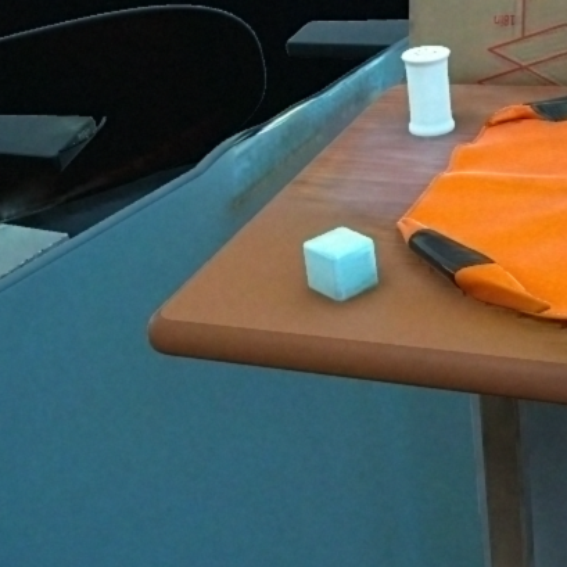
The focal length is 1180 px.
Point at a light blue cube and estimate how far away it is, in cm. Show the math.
Position in the image: (330, 259)
Endpoints: (335, 228), (346, 299)
Size in pixels = sqrt((346 - 335)**2 + (299 - 228)**2) = 72 px
Actual size ~ 3.6 cm
Distance = focal length * actual size / size in pixels = 1180 * 3.6 / 72 = 59.0 cm
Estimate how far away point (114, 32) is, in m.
1.216
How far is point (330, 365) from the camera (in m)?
0.525
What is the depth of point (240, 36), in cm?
128.7
